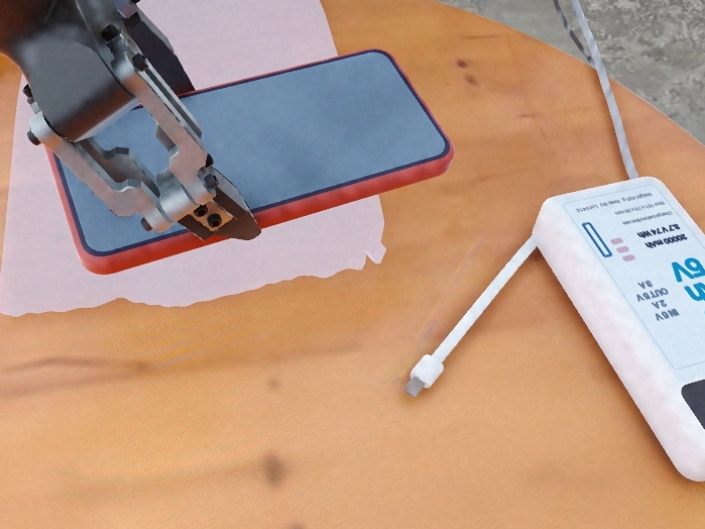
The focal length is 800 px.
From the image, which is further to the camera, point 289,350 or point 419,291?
point 419,291

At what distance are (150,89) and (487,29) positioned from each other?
0.362m

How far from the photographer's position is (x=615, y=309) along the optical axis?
1.211 feet

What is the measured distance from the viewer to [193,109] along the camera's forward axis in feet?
1.139

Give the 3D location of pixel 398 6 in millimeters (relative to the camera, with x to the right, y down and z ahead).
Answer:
(32, -180, 552)

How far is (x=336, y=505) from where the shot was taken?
331 millimetres

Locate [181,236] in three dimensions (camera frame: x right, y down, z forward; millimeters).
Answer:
(-68, -11, 310)

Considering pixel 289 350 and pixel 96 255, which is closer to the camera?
pixel 96 255

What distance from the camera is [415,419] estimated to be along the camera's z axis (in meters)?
0.358

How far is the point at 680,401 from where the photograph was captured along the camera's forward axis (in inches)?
13.44

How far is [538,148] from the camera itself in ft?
1.552

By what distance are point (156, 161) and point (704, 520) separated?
0.272 meters

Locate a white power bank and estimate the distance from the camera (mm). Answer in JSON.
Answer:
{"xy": [624, 256], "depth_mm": 386}

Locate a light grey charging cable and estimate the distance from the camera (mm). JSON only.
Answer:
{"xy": [619, 129], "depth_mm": 481}

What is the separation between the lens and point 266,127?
1.136 ft

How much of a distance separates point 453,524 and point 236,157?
0.176 metres

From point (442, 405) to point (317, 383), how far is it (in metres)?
0.057

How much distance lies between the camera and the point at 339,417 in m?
0.355

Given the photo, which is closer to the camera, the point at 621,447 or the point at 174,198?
the point at 174,198
